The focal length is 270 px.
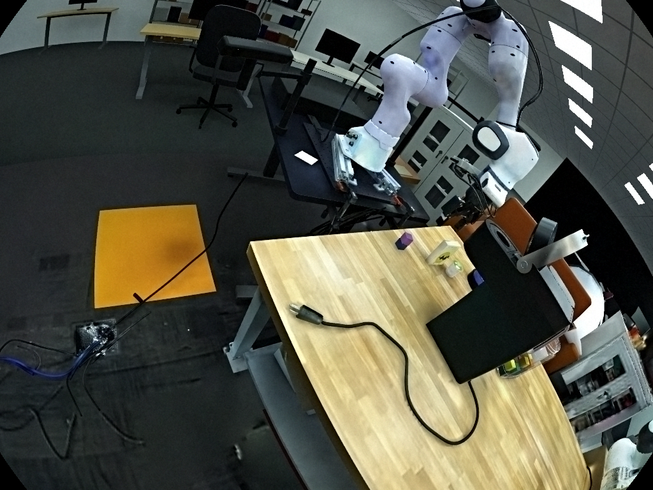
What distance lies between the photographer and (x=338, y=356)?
463mm

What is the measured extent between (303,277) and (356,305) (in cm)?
13.0

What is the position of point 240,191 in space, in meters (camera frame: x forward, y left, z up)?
(1.761, 0.595, 0.374)

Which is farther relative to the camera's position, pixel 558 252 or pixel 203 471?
pixel 203 471

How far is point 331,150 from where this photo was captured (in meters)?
0.97

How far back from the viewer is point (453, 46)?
0.56m

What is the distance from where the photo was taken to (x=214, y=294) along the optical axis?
1198 mm

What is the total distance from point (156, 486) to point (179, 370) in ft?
1.67

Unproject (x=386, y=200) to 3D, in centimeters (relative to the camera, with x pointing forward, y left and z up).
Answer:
(90.4, -21.0, 15.4)

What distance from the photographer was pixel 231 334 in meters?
1.11

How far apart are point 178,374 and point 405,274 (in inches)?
37.21

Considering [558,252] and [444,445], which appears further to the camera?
[444,445]

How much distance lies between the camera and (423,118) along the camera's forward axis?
3.325 ft

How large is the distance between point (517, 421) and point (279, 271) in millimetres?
803

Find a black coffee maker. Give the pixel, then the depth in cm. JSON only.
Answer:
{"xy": [513, 299], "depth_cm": 43.4}

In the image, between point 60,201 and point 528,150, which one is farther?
point 60,201

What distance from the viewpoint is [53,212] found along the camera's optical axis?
0.94m

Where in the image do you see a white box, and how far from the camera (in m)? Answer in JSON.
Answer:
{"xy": [442, 249], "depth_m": 0.757}

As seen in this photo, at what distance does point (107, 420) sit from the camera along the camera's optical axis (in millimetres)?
600
